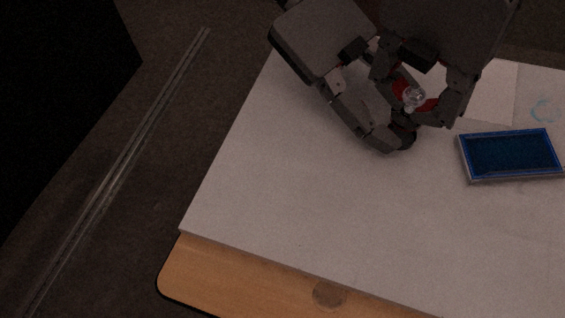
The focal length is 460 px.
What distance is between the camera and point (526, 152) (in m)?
0.708

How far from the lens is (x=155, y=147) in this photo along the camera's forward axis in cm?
155.8

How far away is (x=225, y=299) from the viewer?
2.158 ft

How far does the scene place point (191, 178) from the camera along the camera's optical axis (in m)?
1.474

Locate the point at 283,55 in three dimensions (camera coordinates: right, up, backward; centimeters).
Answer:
(0.2, 16.2, -72.0)

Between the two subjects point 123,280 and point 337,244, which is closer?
point 337,244

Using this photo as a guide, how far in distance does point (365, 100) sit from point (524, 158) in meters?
0.269

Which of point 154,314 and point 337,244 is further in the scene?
point 154,314

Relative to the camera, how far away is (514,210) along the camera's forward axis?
671 millimetres

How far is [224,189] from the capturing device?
73.7 cm

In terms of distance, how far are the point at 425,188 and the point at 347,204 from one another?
4.77 inches

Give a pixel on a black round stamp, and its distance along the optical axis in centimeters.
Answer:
[412, 101], 65.7 centimeters

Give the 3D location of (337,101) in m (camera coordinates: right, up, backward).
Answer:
(0.084, 0.088, -0.701)

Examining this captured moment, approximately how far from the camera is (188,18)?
1916 mm

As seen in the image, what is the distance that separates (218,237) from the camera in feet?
2.270

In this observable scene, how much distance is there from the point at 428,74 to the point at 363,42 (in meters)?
0.193

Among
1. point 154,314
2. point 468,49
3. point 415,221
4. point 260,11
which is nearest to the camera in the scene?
point 468,49

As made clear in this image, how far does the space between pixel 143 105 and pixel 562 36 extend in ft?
5.023
